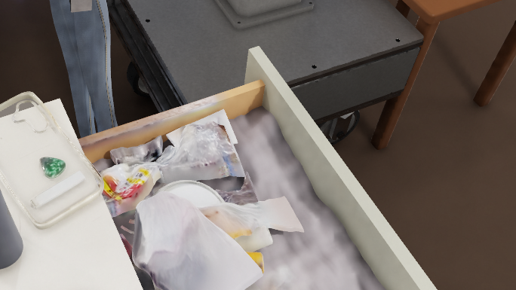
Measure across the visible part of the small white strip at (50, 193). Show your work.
True size: about 5.9 cm
Endpoints: (32, 204), (83, 174)
Size in the image = sqrt((83 - 32)^2 + (204 - 174)^2) = 59 px
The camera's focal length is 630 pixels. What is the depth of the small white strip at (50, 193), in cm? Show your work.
Depth = focal length * true size / size in the image = 630 * 5.9 / 59 = 63.0 cm
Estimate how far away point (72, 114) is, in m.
1.607
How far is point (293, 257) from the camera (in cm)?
71.4
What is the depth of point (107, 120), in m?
1.239
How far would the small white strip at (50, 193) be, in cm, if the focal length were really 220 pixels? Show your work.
Depth = focal length * true size / size in the image = 220 * 5.9 / 59 = 22.0 cm
